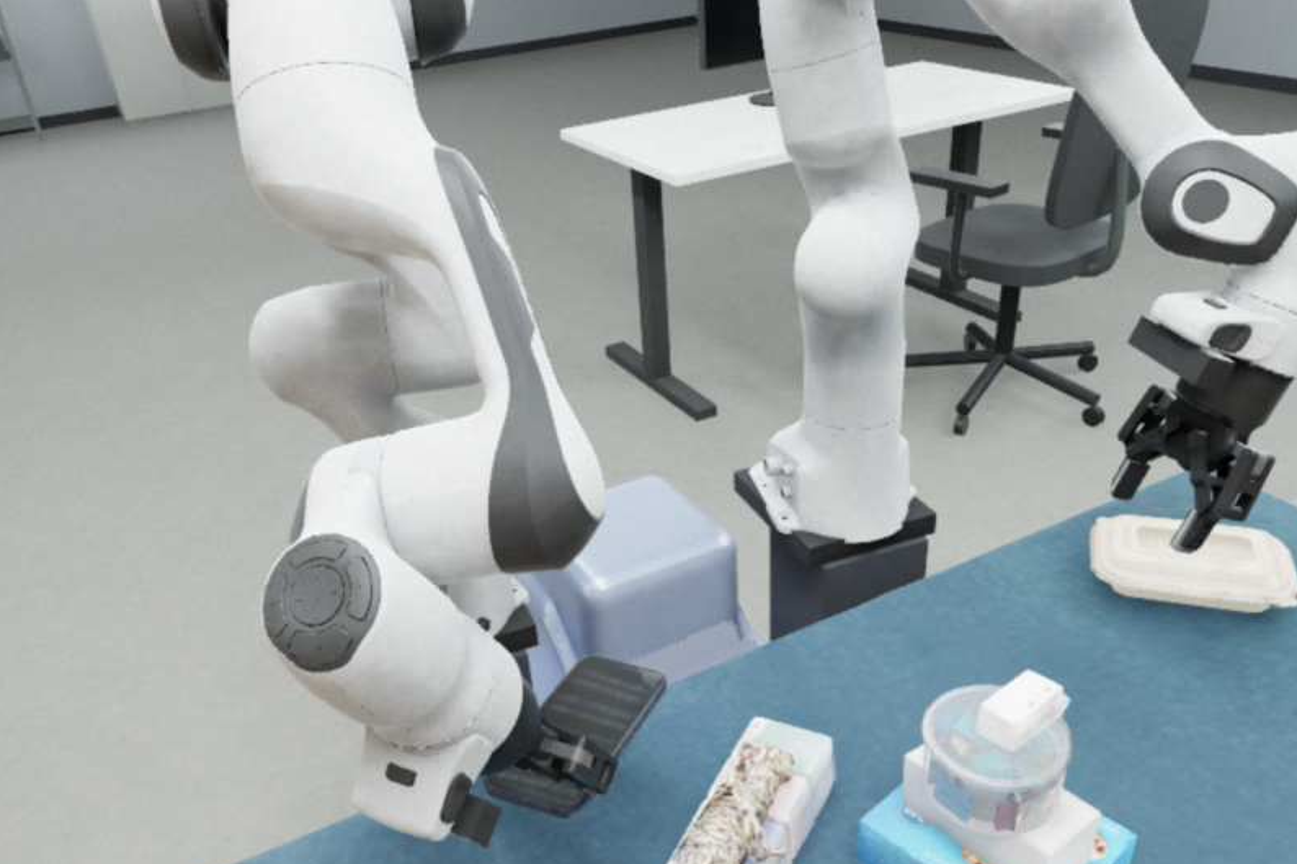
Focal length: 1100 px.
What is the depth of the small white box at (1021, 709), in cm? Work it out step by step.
Actual size ≈ 6.7 cm
Opposite edges: (985, 737), (1056, 683)
Size in the image = √((1056 - 985)² + (737 - 683)²) = 89 px
Depth = focal length · actual size / size in the image = 1100 · 6.7 / 89 = 82.8 cm
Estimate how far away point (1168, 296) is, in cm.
88.8
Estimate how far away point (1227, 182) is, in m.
0.83
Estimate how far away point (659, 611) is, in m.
1.29
